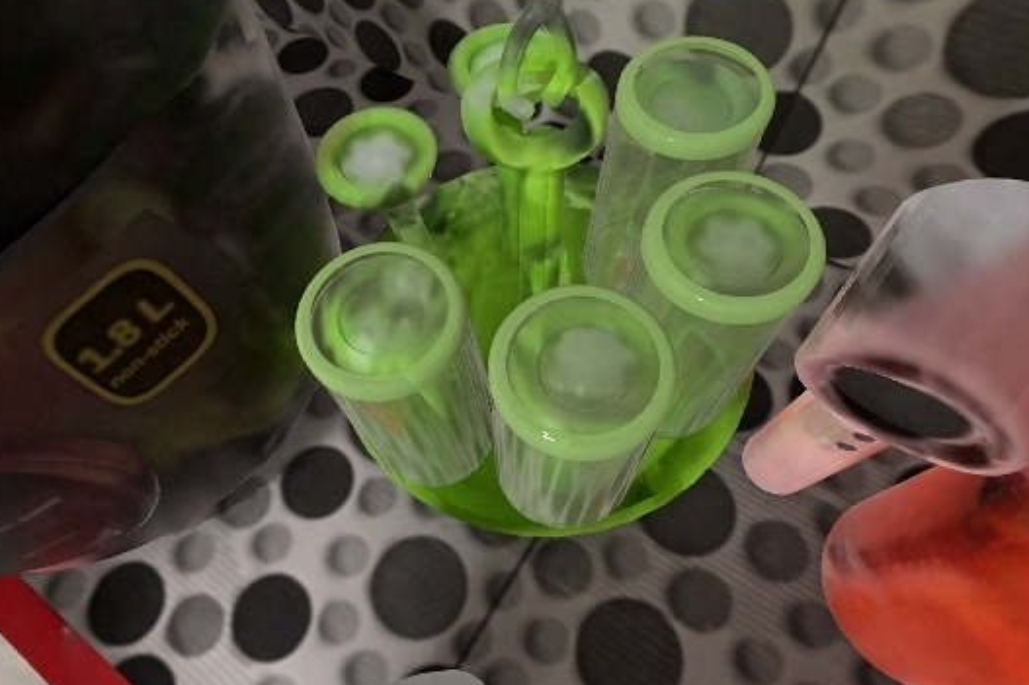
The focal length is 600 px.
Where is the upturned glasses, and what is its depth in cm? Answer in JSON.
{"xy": [580, 459], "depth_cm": 16.0}
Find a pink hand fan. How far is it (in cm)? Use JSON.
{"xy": [903, 334], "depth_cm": 13.7}
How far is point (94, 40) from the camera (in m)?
0.127
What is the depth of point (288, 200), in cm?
22.0
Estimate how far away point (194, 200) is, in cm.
16.7
